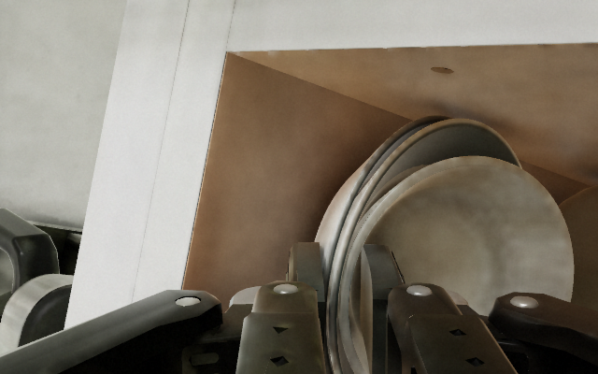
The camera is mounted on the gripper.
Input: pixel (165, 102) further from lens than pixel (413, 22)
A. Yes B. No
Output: A
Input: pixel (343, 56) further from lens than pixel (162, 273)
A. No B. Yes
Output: A
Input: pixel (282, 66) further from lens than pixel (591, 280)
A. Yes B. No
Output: B
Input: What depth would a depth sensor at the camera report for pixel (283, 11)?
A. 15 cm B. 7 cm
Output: A
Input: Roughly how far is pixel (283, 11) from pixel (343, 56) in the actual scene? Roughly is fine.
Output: 2 cm
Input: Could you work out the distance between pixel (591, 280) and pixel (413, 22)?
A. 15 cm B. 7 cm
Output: A
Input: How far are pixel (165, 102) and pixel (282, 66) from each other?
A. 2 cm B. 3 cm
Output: B
